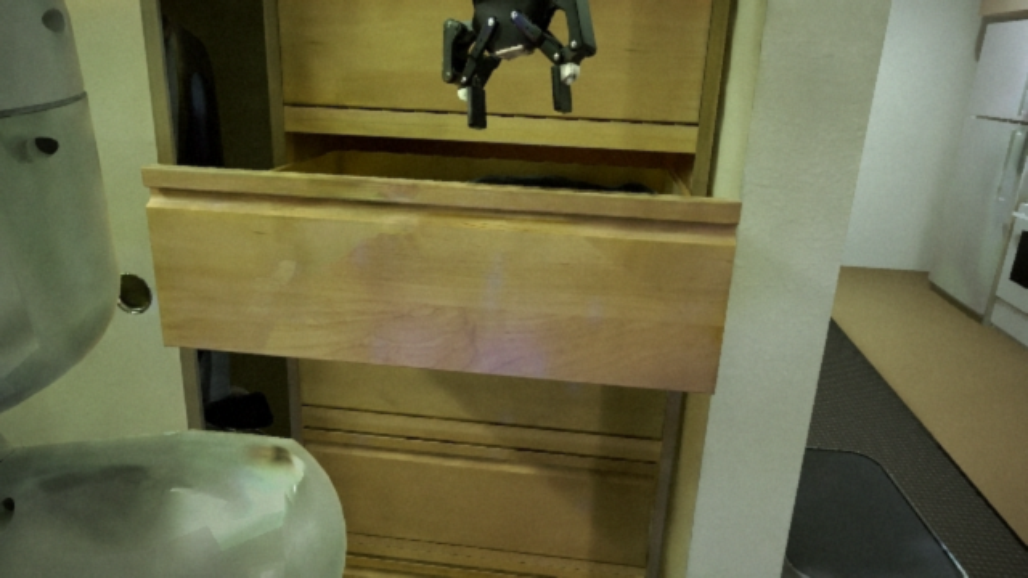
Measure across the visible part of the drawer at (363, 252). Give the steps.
Actual span ≈ 60.6 cm
Opposite edges: (149, 234), (730, 285)
Apparent span = √((730 - 149)² + (285 - 234)²) = 583 px
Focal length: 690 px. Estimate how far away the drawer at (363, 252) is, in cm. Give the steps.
Depth = focal length × actual span / apparent span = 690 × 60.6 / 583 = 71.7 cm
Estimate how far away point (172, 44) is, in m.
1.29
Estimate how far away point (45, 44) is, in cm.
20.6
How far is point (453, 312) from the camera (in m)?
0.73
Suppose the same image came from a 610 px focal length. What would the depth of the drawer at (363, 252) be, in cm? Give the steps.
Depth = focal length × actual span / apparent span = 610 × 60.6 / 583 = 63.4 cm
